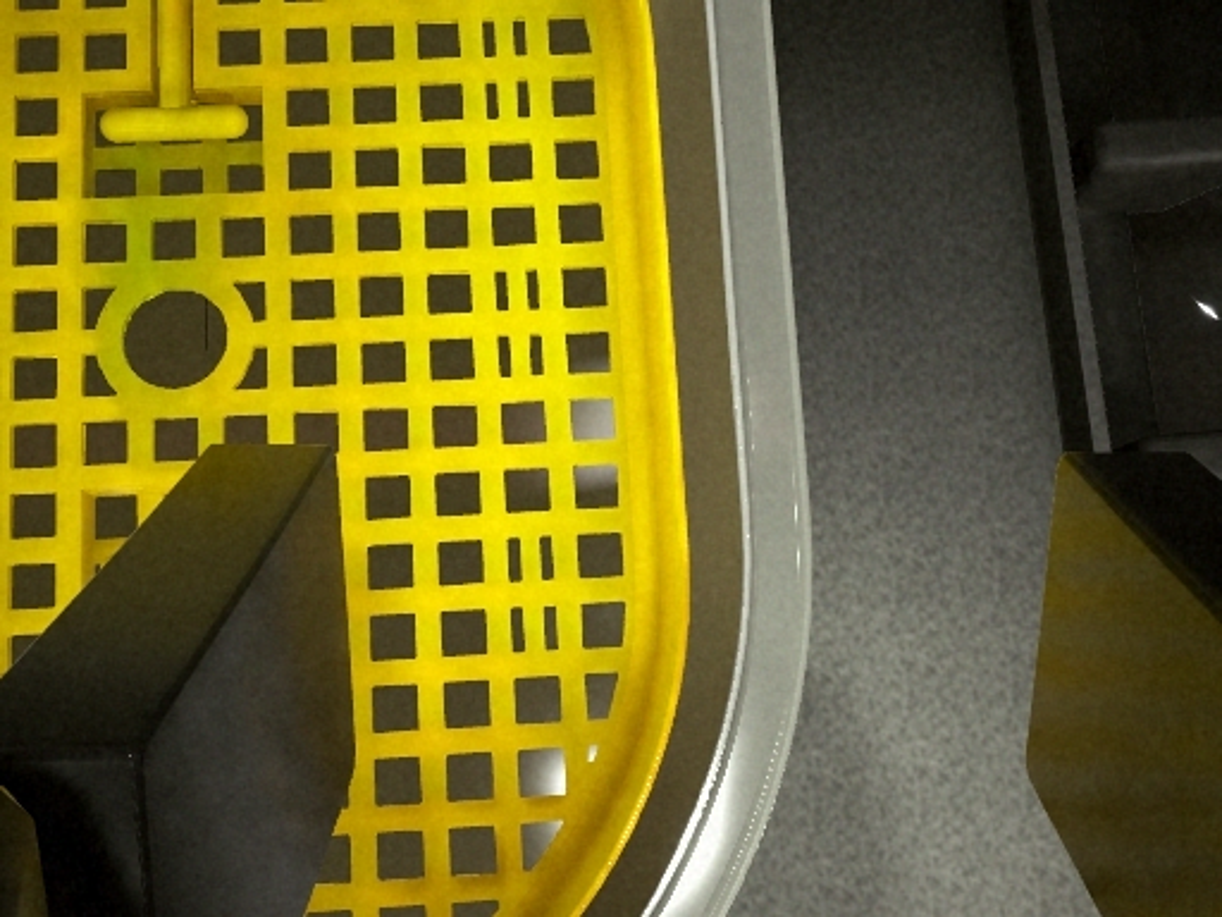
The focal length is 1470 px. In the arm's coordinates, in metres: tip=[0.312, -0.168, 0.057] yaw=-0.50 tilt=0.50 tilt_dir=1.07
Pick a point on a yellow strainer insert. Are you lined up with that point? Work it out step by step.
Yellow strainer insert: pixel (161, 44)
Going straight down, the gripper lands at: (647, 678)
Gap right in the picture ≈ -0.078 m
Gap up in the picture ≈ 0.102 m
Picture right, in the arm's axes = (cos(yaw), sin(yaw)) = (cos(-0.50), sin(-0.50)) = (0.878, -0.479)
Picture up, in the arm's axes = (-sin(yaw), cos(yaw)) = (0.479, 0.878)
Move = gap right × picture right + gap up × picture up = -0.078 × (0.878, -0.479) + 0.102 × (0.479, 0.878) = (-0.020, 0.127) m
Target = tip + move = (0.312, -0.168) + (-0.020, 0.127) = (0.292, -0.041) m
Length of the move = √((-0.020)² + 0.127²) = 0.129 m
Lined up (within 0.02 m)? 0.129 ≥ 0.02, so no
